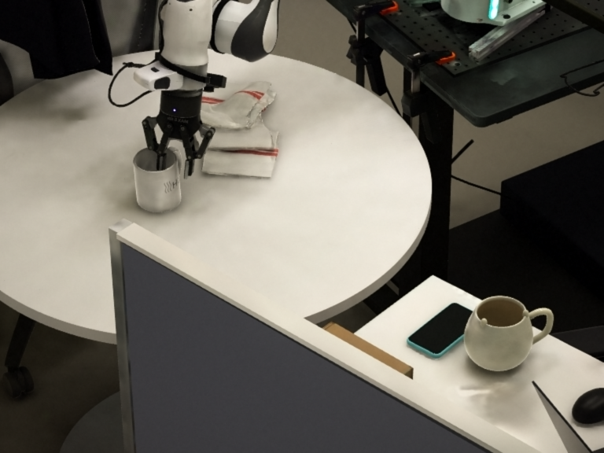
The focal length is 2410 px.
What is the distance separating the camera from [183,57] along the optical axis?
14.113ft

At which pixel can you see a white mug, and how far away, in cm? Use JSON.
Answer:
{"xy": [151, 180], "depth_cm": 439.8}

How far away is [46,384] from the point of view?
519.0cm

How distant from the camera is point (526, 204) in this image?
17.546 feet

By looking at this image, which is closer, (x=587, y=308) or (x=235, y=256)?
(x=235, y=256)

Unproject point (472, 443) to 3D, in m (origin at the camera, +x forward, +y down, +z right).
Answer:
(3.167, 0.286, 0.224)

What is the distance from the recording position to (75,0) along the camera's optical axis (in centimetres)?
454.3

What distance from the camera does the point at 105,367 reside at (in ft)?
17.163

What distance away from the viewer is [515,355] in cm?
405.0

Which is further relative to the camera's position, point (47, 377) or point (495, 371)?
point (47, 377)

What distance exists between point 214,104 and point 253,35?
15.18 inches

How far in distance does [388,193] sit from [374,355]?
0.560 m

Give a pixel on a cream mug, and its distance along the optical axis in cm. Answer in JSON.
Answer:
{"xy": [493, 338], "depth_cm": 403.1}

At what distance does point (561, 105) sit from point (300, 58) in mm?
689

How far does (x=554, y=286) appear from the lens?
5.265 metres

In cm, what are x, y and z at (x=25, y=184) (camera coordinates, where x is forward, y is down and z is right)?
(451.7, -7.9, -51.9)

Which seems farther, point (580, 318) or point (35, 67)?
point (580, 318)

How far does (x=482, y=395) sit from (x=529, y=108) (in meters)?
0.736

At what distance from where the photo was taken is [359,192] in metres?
4.491
